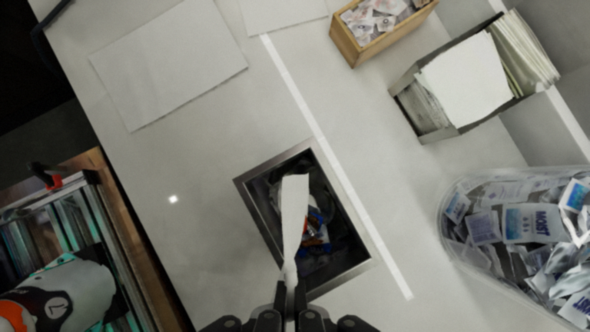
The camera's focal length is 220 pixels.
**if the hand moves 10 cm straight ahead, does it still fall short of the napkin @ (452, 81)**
Yes.

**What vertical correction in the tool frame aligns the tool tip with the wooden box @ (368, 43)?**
Up by 32.4 cm.

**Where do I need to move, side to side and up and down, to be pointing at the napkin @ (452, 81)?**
Right by 25.4 cm, then up by 23.1 cm.

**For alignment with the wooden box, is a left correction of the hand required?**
No.

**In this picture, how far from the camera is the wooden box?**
41.7 cm.

